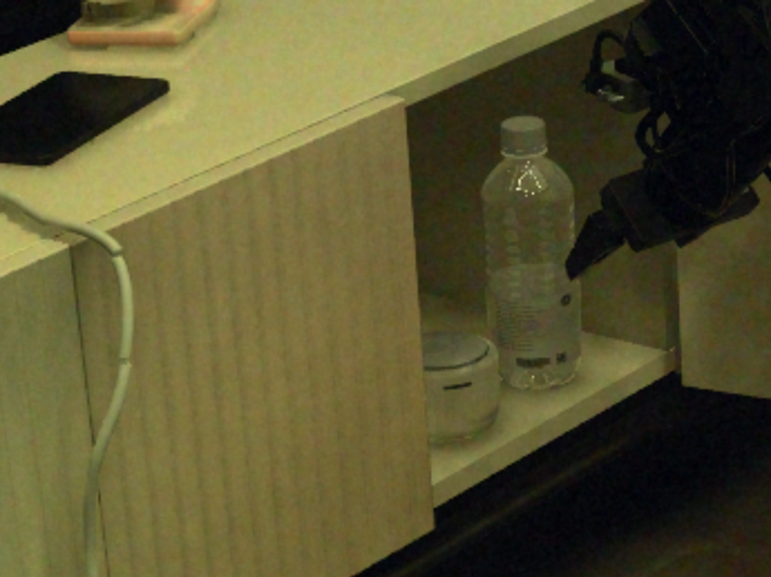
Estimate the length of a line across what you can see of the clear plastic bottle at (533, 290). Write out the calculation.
Actual size ≈ 16.9 cm
Edges: (526, 154), (538, 388)
Size in pixels = √((538 - 526)² + (388 - 154)²) = 234 px
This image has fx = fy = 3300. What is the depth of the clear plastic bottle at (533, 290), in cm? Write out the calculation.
Depth = focal length · actual size / size in pixels = 3300 · 16.9 / 234 = 238.3 cm
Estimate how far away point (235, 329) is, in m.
2.00
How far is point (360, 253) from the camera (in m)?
2.07
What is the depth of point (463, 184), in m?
2.47
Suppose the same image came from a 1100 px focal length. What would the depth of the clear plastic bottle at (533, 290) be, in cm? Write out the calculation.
Depth = focal length · actual size / size in pixels = 1100 · 16.9 / 234 = 79.4 cm
